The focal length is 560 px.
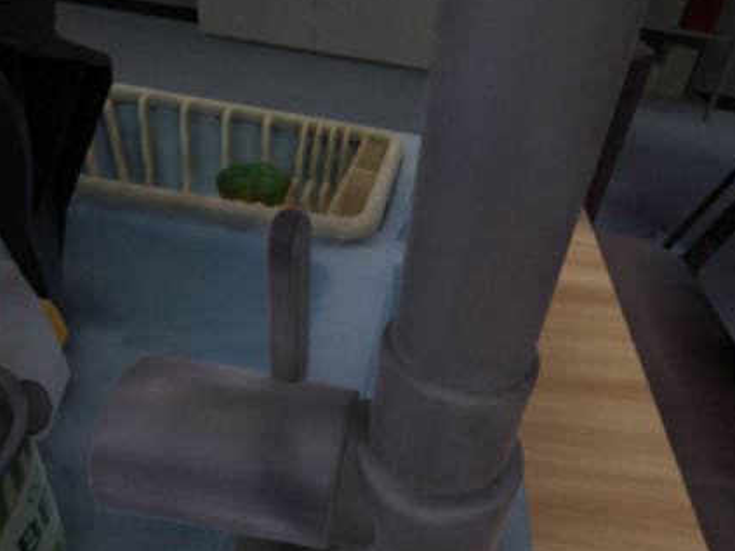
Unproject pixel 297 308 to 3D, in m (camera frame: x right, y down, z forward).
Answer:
(-0.010, 0.005, 0.084)

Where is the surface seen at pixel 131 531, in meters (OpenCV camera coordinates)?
(-0.074, 0.080, 0.184)

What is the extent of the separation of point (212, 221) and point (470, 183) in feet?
0.660

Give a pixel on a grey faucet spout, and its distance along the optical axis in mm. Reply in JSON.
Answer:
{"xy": [532, 143], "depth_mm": 51}

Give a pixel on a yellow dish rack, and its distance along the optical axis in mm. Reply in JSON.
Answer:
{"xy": [379, 150], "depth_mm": 338}

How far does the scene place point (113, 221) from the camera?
24.2 centimetres

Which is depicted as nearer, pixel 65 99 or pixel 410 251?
pixel 410 251

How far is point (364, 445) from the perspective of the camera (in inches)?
3.33

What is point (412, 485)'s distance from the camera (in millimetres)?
78

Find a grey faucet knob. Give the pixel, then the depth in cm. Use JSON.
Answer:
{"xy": [219, 452], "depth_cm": 8.4}

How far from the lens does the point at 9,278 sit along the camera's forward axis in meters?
0.193

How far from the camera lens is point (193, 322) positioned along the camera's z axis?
0.253 meters

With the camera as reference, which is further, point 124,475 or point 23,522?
point 23,522

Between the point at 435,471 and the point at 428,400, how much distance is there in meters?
0.013

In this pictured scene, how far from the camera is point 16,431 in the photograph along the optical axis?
14.1 centimetres

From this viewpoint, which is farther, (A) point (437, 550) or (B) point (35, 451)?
(B) point (35, 451)

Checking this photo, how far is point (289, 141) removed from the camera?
0.349m

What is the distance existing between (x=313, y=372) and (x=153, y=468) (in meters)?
0.087

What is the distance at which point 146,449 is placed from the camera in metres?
0.084
